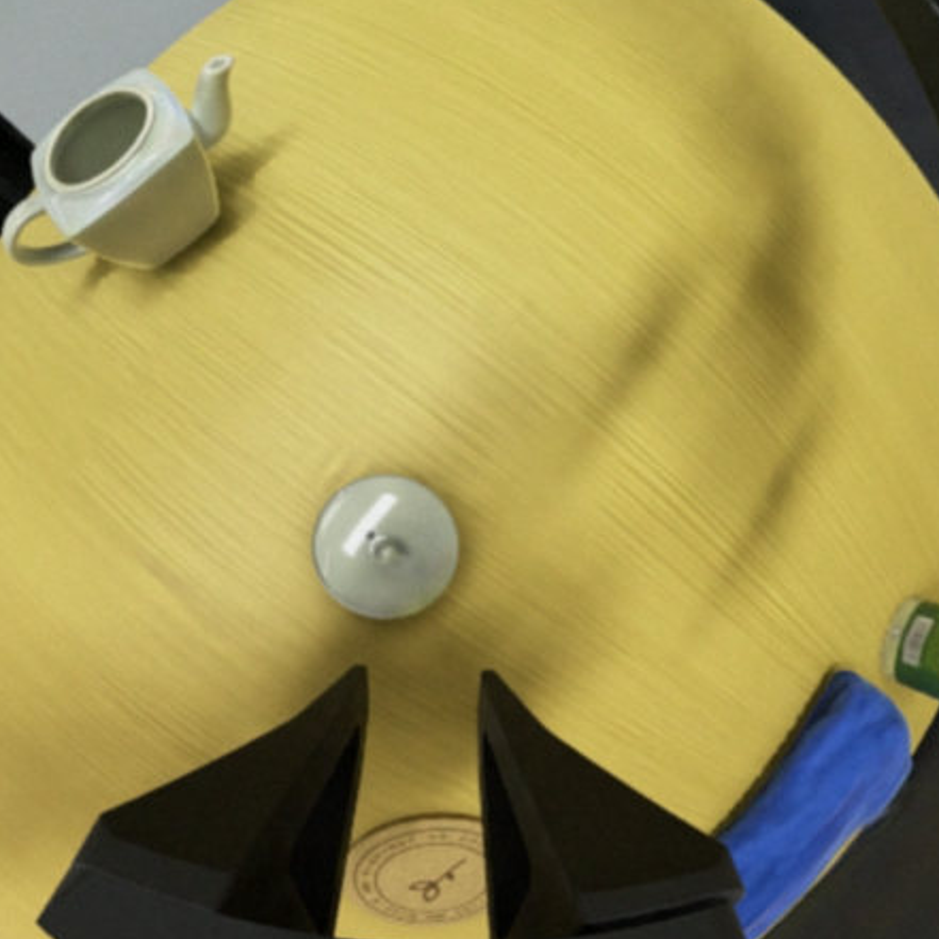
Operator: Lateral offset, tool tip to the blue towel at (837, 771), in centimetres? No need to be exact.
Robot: right 24 centimeters
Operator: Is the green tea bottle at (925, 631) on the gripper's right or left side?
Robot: right
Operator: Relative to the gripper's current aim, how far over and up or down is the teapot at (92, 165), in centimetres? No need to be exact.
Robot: left 15 centimeters, then up 17 centimeters
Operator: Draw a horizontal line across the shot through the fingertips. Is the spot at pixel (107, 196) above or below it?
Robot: above
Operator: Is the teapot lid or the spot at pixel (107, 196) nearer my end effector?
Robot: the teapot lid
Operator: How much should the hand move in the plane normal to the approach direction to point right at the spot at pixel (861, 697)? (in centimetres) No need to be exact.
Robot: right 25 centimeters, then down 10 centimeters
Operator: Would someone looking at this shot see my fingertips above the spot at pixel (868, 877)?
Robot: yes
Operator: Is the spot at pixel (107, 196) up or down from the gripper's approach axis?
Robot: up
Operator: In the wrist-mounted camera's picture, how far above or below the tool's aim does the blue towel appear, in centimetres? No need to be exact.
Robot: down 14 centimeters
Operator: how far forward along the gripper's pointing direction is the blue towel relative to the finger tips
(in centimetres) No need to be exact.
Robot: about 3 centimeters
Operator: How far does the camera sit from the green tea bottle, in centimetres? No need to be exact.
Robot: about 18 centimeters
